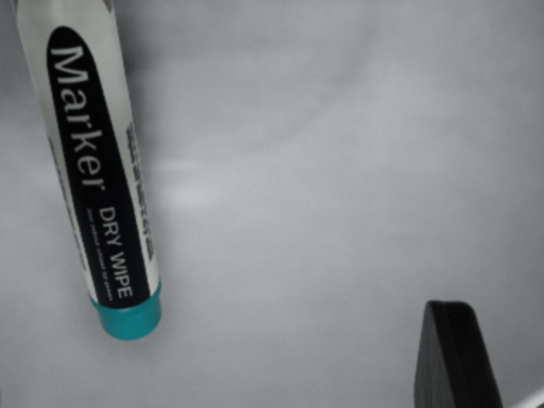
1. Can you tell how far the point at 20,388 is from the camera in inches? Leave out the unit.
7.2
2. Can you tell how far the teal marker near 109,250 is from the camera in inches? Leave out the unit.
6.5
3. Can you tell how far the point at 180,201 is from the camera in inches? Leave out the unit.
7.8
